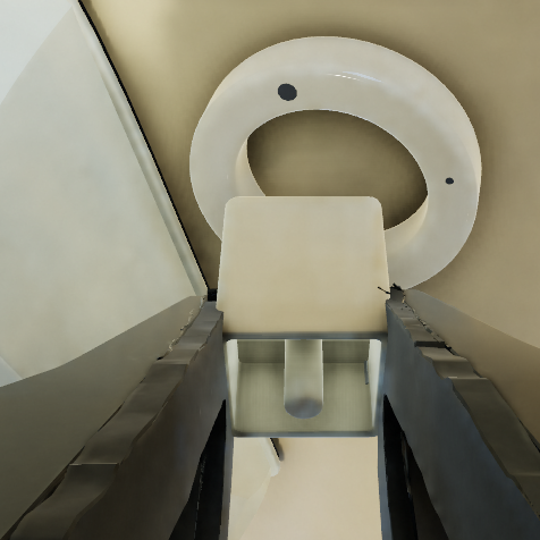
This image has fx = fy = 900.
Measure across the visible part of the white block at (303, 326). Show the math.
True size ≈ 2.8 cm
Edges: (303, 196), (303, 437)
Size in pixels = 437 - 196 = 241 px
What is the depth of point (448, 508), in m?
0.06
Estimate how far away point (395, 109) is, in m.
0.11
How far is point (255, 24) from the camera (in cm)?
11.3
